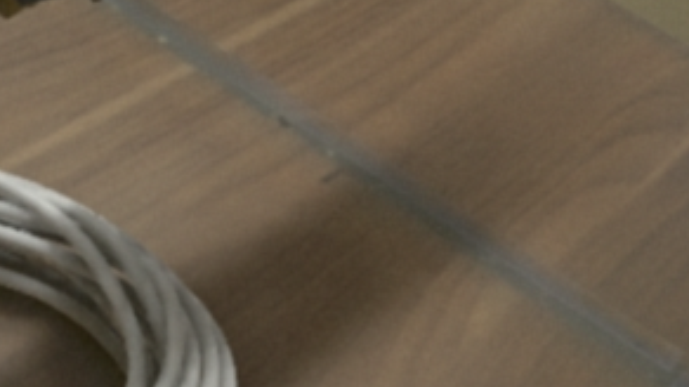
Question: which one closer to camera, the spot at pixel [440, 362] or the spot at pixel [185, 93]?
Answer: the spot at pixel [440, 362]

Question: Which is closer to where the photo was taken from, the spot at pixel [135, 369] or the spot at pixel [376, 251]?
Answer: the spot at pixel [135, 369]

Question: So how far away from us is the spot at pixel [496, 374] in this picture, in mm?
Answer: 503 mm

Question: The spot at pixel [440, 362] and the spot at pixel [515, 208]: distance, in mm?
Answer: 99 mm

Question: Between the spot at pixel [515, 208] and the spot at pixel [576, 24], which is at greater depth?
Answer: the spot at pixel [576, 24]

